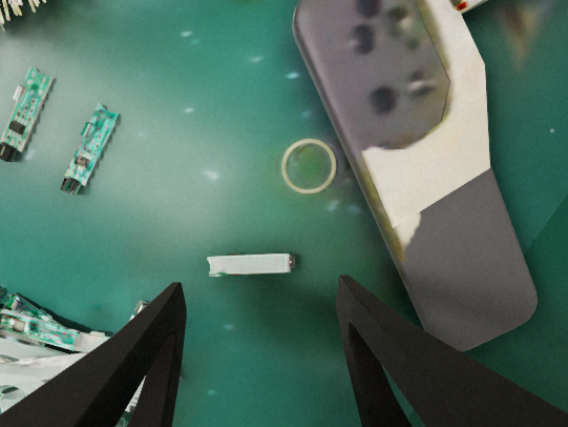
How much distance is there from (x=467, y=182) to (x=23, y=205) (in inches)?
6.94

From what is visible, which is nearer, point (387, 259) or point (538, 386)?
point (387, 259)

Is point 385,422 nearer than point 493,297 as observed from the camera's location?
Yes

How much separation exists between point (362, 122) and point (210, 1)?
72 millimetres

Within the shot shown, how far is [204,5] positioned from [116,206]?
8.5 centimetres

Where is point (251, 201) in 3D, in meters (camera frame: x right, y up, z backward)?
(-0.014, 0.005, -0.136)

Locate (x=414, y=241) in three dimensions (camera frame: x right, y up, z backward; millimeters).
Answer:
(51, -11, -134)

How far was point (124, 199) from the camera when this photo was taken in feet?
0.425

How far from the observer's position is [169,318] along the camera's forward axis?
0.089 metres

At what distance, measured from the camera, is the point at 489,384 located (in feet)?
0.185

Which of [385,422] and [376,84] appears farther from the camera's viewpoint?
[376,84]

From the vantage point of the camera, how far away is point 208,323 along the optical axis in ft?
0.472

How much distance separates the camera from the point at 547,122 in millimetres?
144

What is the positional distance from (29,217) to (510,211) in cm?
20.3

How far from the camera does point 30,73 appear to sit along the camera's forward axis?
11.6 centimetres

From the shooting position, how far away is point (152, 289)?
0.138 meters

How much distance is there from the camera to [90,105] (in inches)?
4.79
